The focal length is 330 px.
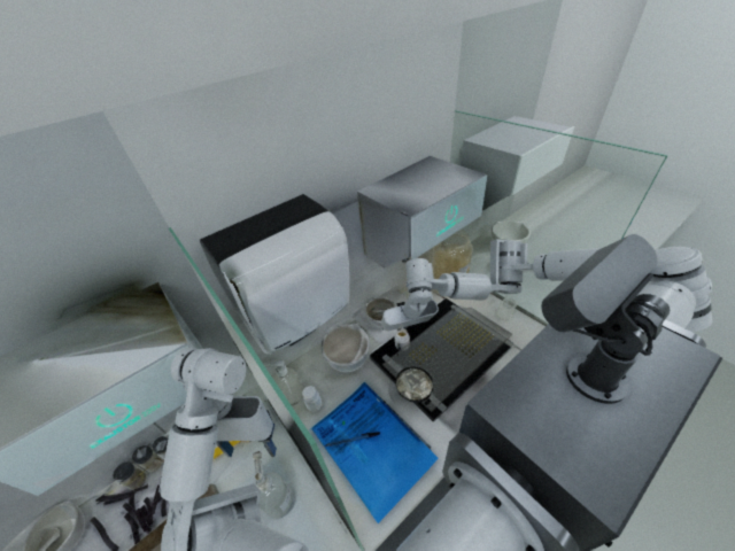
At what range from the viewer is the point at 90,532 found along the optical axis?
2.790ft

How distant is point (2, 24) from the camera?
0.431 meters

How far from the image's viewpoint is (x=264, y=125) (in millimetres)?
727

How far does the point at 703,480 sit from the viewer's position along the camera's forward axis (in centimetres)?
163.3

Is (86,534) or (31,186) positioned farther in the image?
(86,534)

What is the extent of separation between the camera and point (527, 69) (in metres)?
1.259

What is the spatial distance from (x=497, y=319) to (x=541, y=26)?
105.6cm

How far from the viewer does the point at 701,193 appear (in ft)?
5.875

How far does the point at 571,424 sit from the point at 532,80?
136.4 centimetres

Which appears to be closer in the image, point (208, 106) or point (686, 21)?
point (208, 106)

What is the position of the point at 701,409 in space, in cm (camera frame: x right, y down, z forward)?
(180.4, 72.6, 187.5)

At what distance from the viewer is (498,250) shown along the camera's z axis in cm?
91.1

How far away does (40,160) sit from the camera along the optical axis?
0.518 m

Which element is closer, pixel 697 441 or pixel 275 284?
pixel 275 284

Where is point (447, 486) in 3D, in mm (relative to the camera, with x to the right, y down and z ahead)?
(333, 893, 1415)

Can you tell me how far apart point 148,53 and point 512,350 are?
126.1cm

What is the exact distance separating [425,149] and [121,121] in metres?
0.845
